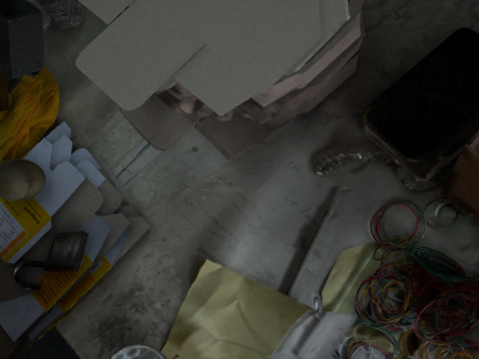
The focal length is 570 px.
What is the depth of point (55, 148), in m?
0.711
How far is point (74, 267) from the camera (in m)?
0.619
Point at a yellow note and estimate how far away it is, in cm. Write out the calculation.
Pixel: (363, 263)
Edge pixels: (328, 311), (368, 243)
Span in pixels = √((368 - 328)² + (311 - 243)²) = 79 px
True span ≈ 8.1 cm
Distance = focal length · true span / span in pixels = 570 · 8.1 / 79 = 58.4 cm
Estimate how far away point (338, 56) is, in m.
0.593
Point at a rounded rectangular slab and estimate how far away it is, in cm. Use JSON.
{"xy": [477, 120], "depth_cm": 58.9}
